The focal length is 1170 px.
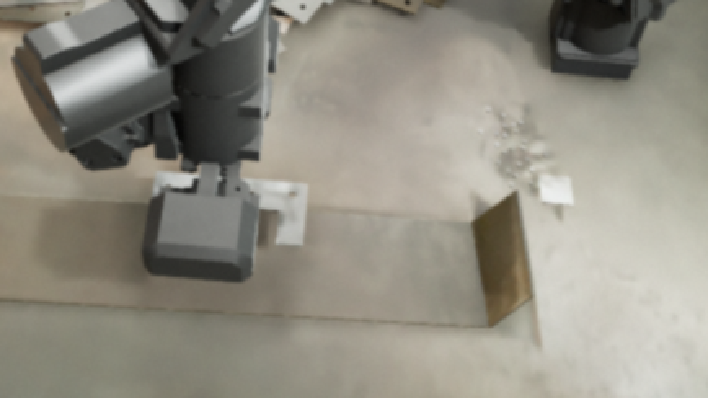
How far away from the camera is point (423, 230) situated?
821 millimetres

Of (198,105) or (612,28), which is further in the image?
(612,28)

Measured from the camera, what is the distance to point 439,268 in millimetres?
805

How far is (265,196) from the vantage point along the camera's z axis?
778mm

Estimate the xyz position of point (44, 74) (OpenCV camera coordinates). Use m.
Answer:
(-0.147, -0.059, 0.555)

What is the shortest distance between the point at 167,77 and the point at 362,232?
0.27 meters

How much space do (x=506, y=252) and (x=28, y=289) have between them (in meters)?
0.32

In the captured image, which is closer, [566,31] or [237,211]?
[237,211]

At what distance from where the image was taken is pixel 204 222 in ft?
2.13

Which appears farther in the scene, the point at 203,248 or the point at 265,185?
the point at 265,185

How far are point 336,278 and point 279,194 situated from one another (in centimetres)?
6.9

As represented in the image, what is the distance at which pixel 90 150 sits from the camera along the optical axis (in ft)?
2.13

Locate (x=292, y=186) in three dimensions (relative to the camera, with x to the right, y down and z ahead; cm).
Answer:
(-4.1, -0.8, 78.4)

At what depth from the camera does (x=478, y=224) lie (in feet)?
2.69

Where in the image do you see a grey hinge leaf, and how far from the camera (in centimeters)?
[287,224], 76.7 centimeters

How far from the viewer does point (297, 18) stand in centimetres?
90.7

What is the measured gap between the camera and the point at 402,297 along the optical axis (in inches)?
31.06

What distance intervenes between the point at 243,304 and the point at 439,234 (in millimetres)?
147
